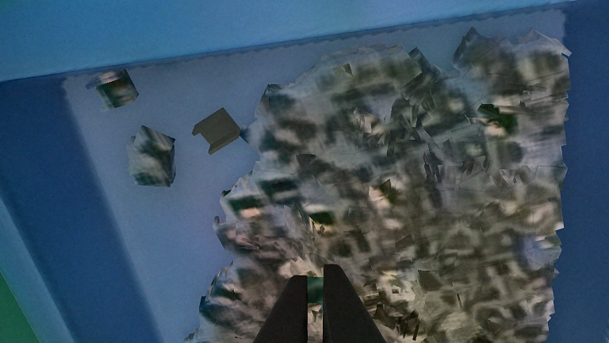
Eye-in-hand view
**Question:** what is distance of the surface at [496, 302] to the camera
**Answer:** ~12.2 centimetres.

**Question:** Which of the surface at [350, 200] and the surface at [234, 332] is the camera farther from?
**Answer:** The surface at [234, 332].

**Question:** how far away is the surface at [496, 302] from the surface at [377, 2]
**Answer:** ~7.4 centimetres.

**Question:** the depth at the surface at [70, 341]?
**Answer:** ~11.4 centimetres.

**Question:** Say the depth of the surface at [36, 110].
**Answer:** ~10.0 centimetres.

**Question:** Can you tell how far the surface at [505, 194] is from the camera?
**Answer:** ~10.8 centimetres.

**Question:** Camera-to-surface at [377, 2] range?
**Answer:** ~7.8 centimetres.

